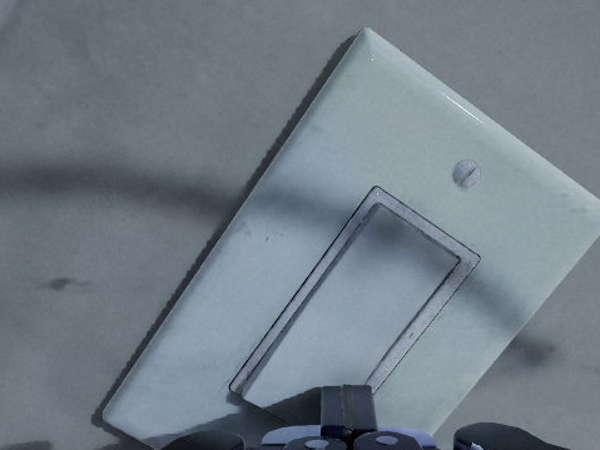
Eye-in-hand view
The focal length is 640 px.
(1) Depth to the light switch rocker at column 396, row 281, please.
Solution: 16.0 centimeters.
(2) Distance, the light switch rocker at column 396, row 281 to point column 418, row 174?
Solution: 2.7 centimeters.
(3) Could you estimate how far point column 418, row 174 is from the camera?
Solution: 15.4 centimeters.
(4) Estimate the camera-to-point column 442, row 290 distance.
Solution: 16.1 centimeters.
